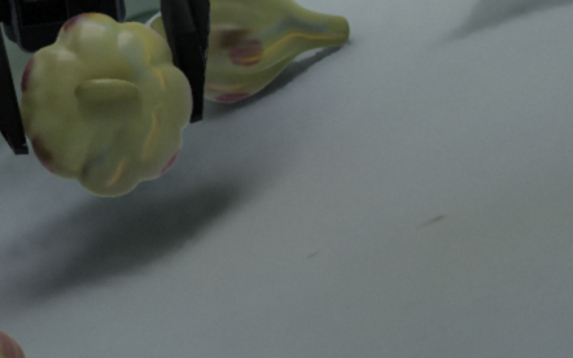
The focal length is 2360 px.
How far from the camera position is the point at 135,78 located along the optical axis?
831 mm

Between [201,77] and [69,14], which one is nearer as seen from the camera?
[201,77]

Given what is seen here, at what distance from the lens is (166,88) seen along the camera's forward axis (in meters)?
0.83

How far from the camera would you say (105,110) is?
2.717ft

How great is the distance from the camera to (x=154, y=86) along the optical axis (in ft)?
2.73

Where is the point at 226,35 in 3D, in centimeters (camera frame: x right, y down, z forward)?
(-2.6, -6.1, 101.4)

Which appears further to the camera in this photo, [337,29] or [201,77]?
[337,29]

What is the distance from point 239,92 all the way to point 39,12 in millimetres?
120

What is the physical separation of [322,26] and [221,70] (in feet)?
0.18

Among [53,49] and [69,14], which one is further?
[69,14]

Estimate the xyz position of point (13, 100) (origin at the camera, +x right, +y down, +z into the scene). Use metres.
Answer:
(-0.096, -0.028, 0.838)

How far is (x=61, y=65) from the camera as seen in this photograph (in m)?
0.83

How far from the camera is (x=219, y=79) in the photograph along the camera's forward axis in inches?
40.33

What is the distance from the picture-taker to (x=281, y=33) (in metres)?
1.03

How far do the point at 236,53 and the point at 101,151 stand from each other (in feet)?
0.65

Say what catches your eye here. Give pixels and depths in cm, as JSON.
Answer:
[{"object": "garlic bulb", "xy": [128, 90], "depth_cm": 82.2}]

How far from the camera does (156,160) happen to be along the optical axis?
2.736ft
